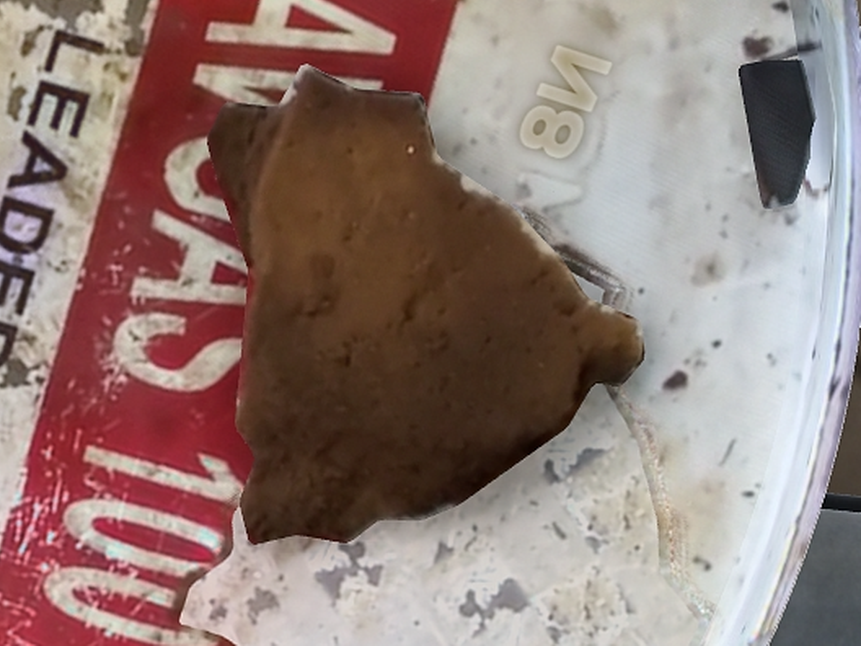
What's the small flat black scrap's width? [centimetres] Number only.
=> 1.4
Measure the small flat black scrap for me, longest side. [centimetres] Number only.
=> 3.1
